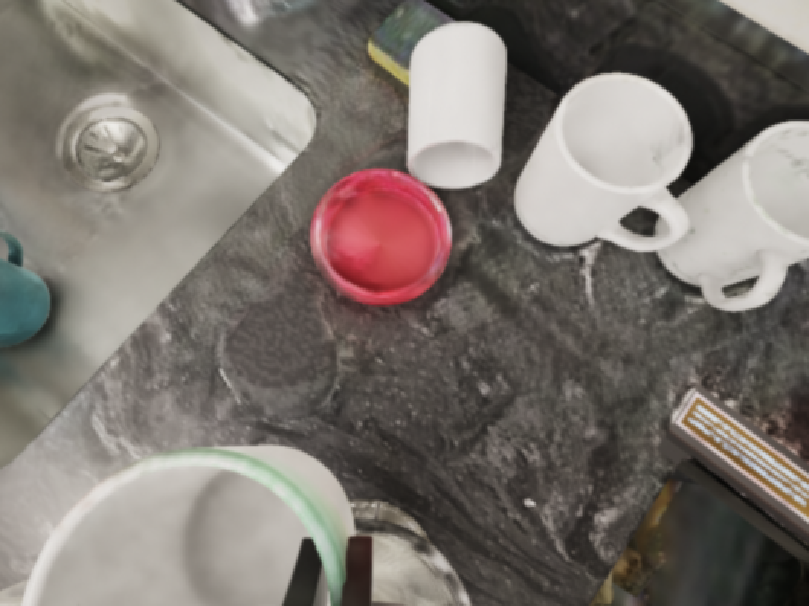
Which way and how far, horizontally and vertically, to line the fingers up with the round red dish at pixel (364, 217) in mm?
It needs 4mm right and 142mm up.
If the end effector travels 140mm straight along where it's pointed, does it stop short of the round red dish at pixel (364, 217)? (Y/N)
Y.
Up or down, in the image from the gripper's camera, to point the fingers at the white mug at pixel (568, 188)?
Shift up, then it points at the white mug at pixel (568, 188).
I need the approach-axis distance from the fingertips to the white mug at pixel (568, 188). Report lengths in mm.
The white mug at pixel (568, 188) is 149mm ahead.
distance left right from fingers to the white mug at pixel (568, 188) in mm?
130mm right.
